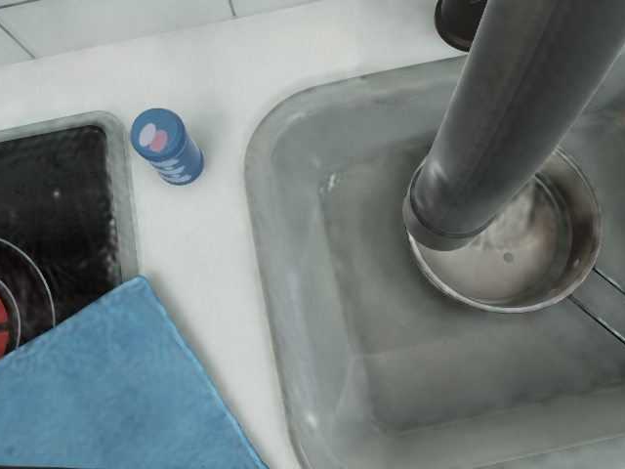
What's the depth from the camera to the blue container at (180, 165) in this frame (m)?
0.211 m

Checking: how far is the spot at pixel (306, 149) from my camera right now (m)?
0.257 m

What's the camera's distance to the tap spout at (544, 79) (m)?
0.073 m

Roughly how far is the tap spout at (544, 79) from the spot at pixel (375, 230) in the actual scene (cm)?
21.5 cm

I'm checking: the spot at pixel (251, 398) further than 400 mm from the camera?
no

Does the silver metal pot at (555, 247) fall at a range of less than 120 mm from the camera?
no

